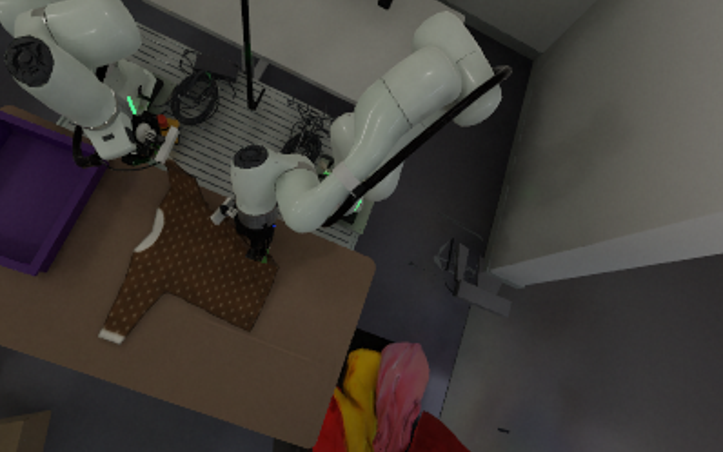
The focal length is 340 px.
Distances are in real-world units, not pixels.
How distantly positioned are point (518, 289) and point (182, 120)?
7.035 feet

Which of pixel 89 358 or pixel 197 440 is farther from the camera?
pixel 197 440

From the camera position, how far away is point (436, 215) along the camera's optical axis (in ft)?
7.454

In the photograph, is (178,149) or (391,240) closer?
(178,149)

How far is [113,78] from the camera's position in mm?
1010

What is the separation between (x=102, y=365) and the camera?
2.736 feet

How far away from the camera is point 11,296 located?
824 mm

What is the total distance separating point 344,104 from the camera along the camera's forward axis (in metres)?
2.319

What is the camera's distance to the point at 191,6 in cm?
133.0

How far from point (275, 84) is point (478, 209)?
5.149 ft

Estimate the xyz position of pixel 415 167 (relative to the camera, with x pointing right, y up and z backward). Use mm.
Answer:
(360, 374, -2330)

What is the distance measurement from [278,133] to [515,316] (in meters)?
1.848

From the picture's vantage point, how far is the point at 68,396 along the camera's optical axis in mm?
1446

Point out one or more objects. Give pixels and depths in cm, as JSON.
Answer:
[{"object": "tub", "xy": [24, 218], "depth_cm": 88.1}, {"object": "pink shirt", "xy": [393, 422], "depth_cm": 131.2}, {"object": "yellow shirt", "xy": [358, 411], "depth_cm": 129.9}]

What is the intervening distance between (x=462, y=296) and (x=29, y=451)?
2221 millimetres

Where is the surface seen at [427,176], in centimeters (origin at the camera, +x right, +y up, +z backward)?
(44.6, 31.5, -233.7)

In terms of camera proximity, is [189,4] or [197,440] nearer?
[189,4]

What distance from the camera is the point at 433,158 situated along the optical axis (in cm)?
239.1
